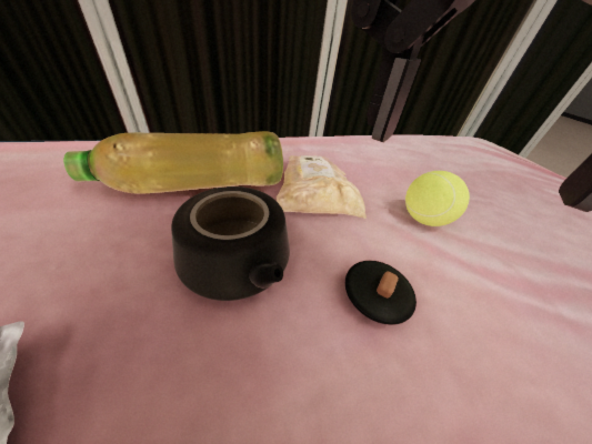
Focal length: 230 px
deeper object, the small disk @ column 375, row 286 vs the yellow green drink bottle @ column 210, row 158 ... yellow green drink bottle
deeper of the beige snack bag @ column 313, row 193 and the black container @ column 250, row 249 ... beige snack bag
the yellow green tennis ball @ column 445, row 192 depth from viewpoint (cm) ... 23.7
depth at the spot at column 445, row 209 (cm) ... 24.0
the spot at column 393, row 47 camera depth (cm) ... 9.7
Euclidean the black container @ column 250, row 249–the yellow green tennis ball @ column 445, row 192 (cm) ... 21.2
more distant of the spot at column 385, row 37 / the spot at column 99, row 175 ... spot at column 99, row 175
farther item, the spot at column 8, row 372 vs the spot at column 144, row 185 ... spot at column 144, row 185
